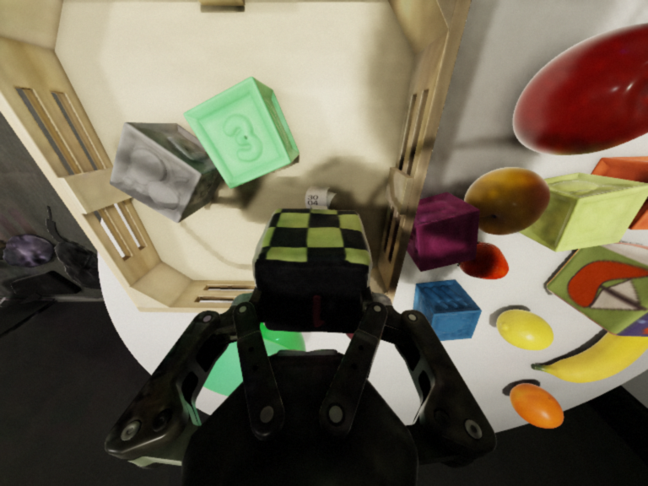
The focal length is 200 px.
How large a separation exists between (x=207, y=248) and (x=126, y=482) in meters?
0.997

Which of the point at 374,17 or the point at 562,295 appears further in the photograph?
the point at 562,295

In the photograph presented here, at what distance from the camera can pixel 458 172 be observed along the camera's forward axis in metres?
0.202

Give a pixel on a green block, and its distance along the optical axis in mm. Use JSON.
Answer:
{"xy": [244, 110], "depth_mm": 133}

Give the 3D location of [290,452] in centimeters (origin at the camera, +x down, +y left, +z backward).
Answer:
(7.3, 1.2, -6.8)

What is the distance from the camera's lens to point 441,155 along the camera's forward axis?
0.194 m

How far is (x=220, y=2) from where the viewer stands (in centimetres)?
13.8

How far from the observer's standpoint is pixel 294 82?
16.3 centimetres

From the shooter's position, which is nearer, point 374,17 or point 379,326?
point 379,326

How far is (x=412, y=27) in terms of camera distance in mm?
136

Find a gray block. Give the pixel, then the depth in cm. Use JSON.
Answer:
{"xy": [186, 175], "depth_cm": 15.3}

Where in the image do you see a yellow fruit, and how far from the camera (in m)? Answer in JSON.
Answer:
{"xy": [517, 198], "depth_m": 0.158}

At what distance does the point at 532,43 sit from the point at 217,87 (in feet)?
0.830

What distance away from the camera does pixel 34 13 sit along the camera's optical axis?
0.439ft

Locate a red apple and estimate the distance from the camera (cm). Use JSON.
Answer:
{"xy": [548, 120], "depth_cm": 14.1}

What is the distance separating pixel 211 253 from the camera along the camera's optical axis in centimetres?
25.0

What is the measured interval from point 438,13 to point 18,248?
6.754 ft

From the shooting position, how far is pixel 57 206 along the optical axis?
3.334ft

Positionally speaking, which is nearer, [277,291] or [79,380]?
[277,291]

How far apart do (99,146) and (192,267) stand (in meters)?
0.150

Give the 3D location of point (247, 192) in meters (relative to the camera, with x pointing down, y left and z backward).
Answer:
(-0.054, 0.082, -0.210)
